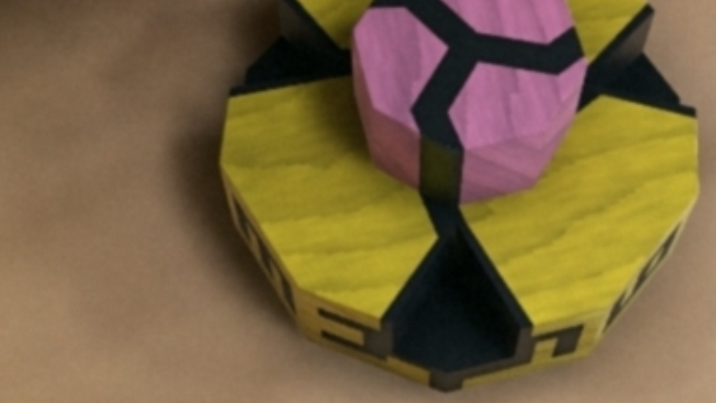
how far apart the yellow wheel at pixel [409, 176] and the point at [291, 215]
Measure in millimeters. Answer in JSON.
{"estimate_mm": 15}
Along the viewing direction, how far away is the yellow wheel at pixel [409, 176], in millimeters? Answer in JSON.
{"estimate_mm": 170}
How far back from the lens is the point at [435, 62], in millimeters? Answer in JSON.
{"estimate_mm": 162}
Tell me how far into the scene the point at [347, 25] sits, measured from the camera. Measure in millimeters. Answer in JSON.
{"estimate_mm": 183}
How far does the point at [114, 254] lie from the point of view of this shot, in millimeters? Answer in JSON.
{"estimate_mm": 193}
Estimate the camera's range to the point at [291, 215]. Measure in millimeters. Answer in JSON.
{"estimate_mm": 172}
